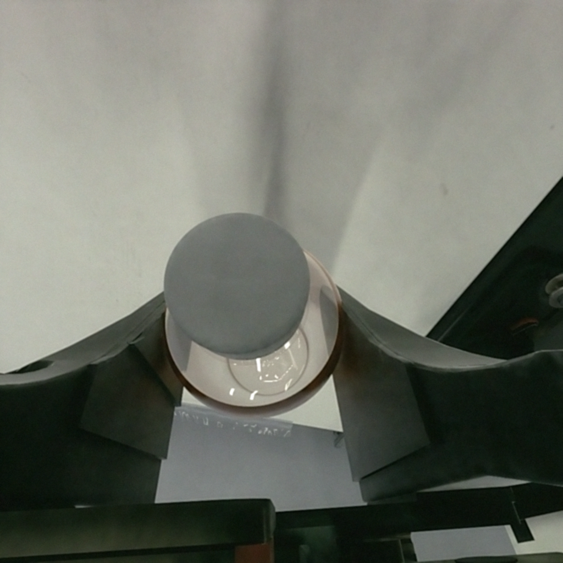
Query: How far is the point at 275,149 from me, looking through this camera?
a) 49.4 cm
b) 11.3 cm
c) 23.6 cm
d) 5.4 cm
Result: c
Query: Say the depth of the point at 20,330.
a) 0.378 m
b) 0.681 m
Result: a
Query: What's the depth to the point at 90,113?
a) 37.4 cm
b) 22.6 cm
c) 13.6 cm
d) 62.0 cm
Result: b
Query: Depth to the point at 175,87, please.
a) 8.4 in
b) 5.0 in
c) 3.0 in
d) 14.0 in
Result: a
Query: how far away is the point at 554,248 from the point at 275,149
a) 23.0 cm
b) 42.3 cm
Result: a
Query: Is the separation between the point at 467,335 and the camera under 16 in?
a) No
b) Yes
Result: b
